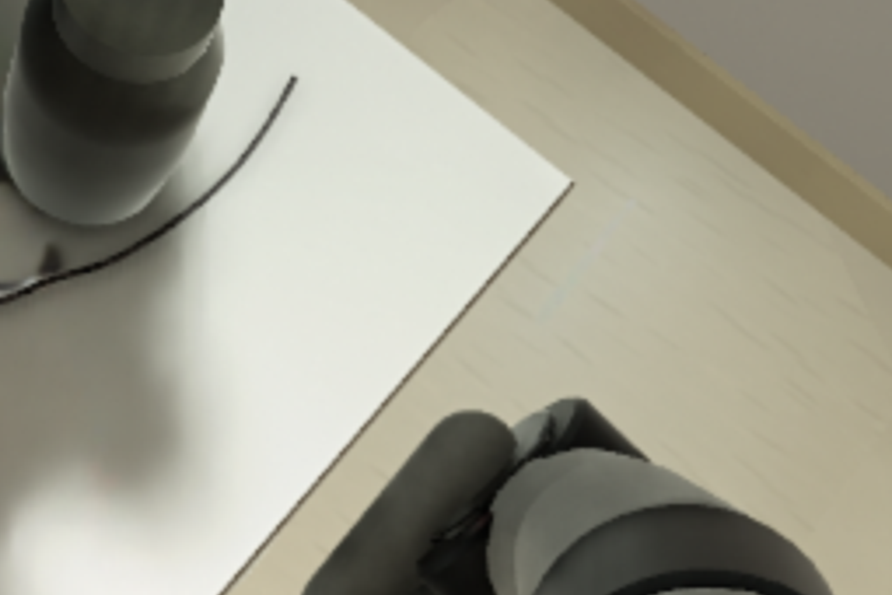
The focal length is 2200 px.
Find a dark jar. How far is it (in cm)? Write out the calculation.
Pixel: (138, 5)
Edges: (17, 37), (209, 101)
Apparent span = √((209 - 17)² + (101 - 37)²) = 202 px
True span ≈ 10.2 cm
Depth = focal length · true span / apparent span = 2200 · 10.2 / 202 = 111.1 cm
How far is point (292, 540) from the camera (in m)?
1.958
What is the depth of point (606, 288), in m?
2.134
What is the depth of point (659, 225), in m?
2.177
